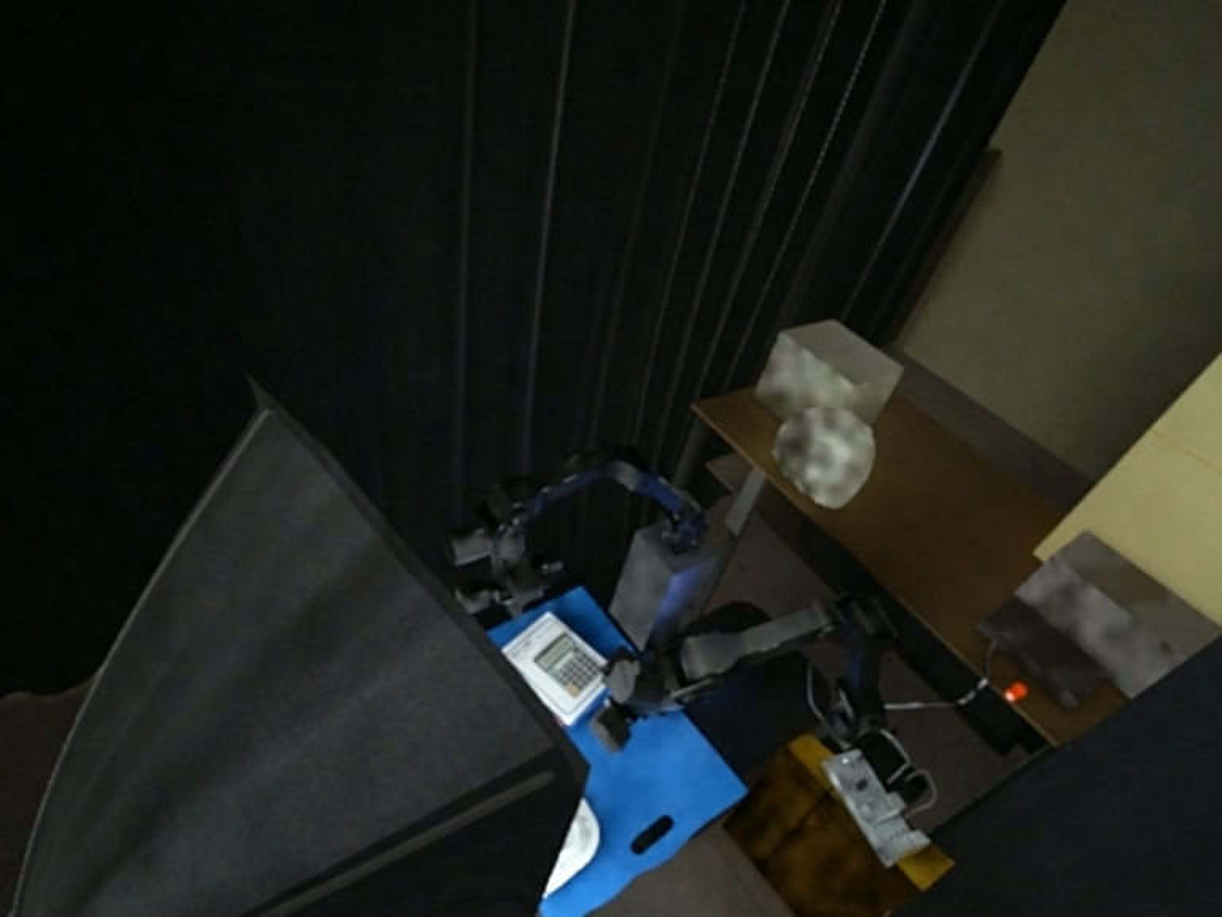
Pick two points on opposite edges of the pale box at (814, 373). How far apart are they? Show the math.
Actual size ≈ 35.7 cm
Edge pixels: (773, 349), (879, 412)
Size in pixels = √((879 − 773)² + (412 − 349)²) = 123 px
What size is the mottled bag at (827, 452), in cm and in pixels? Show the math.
Actual size ≈ 24.3 cm
Edge pixels: (792, 417), (860, 485)
Size in pixels = √((860 − 792)² + (485 − 417)²) = 96 px
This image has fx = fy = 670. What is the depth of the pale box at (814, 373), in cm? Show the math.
Distance = focal length × actual size / size in pixels = 670 × 35.7 / 123 = 194.5 cm
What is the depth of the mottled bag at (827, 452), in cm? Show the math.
Distance = focal length × actual size / size in pixels = 670 × 24.3 / 96 = 169.6 cm
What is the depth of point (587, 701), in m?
1.141
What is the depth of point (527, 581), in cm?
111.4
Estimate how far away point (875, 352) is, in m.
1.890
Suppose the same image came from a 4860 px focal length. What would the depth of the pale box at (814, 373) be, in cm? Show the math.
Distance = focal length × actual size / size in pixels = 4860 × 35.7 / 123 = 1410.6 cm
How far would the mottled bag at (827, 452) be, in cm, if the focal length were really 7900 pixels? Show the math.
Distance = focal length × actual size / size in pixels = 7900 × 24.3 / 96 = 1999.7 cm
